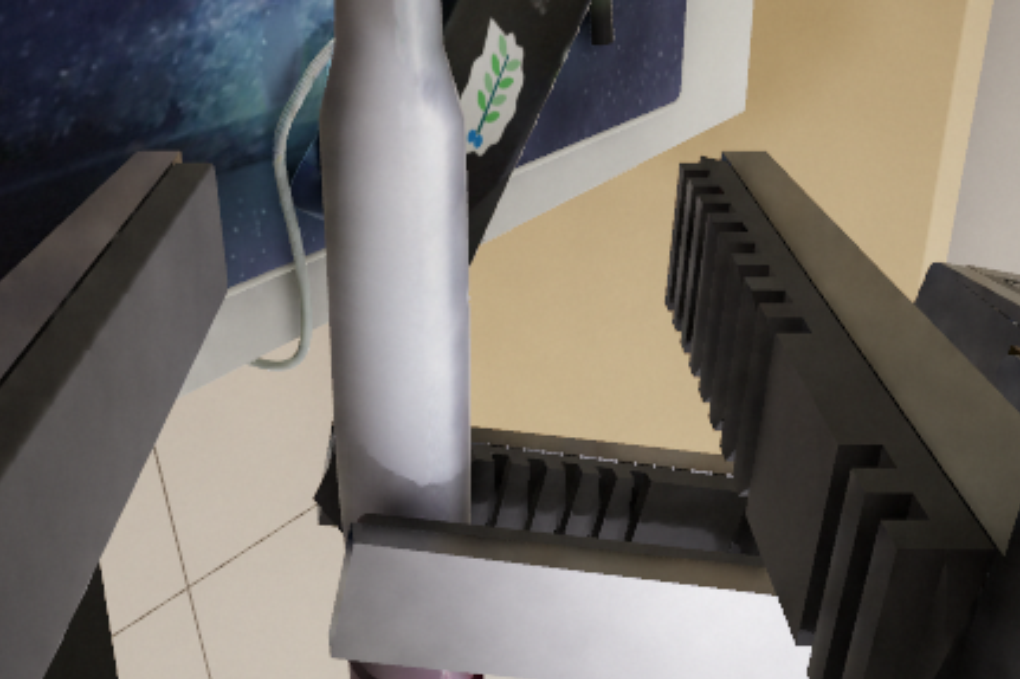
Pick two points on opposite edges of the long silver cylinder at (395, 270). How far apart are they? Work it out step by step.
Actual span ≈ 1.2 cm
Opposite edges: (326, 272), (468, 268)
Apparent span = √((468 - 326)² + (272 - 268)²) = 142 px
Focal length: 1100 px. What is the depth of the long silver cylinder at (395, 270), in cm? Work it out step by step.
Depth = focal length · actual span / apparent span = 1100 · 1.2 / 142 = 9.3 cm
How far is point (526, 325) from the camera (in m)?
1.38
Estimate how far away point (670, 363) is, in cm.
125.6
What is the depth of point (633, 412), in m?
1.33
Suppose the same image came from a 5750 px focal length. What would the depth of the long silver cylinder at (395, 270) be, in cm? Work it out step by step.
Depth = focal length · actual span / apparent span = 5750 · 1.2 / 142 = 48.6 cm
